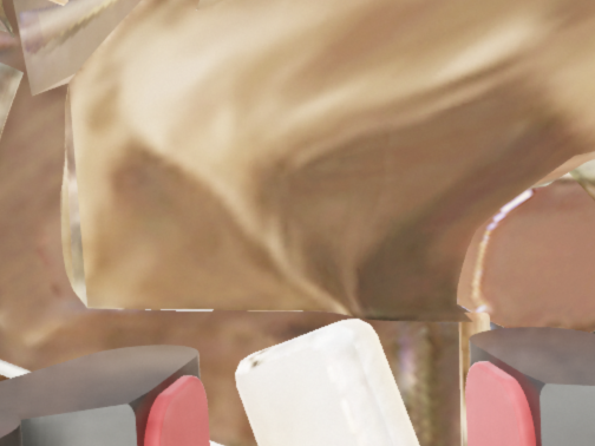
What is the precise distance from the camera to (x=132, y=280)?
0.152 meters

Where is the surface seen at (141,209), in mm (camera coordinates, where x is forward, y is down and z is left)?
(148, -3, 31)

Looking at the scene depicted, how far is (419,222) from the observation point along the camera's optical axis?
14.9cm

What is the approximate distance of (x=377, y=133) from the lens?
14.3cm

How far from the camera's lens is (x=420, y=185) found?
143 mm

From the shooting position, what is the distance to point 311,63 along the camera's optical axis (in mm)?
138

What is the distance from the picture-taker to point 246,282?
0.482 feet

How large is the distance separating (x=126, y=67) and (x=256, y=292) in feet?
0.163

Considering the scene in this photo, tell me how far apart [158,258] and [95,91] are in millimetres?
35

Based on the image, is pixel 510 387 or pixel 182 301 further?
pixel 182 301

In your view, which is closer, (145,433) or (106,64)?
(145,433)

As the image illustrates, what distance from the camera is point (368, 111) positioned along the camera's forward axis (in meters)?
0.141

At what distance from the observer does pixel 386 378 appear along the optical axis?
0.153 m

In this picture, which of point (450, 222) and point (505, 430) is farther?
point (450, 222)

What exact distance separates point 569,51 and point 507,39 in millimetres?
10

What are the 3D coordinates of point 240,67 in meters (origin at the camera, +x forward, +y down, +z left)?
(0.141, -0.029, 0.011)

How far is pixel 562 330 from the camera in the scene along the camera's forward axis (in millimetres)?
152

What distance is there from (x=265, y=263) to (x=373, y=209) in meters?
0.025

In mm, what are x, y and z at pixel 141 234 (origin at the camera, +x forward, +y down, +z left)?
(150, 2, 31)

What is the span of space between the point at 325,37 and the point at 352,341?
6.0 centimetres

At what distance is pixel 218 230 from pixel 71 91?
0.127 ft
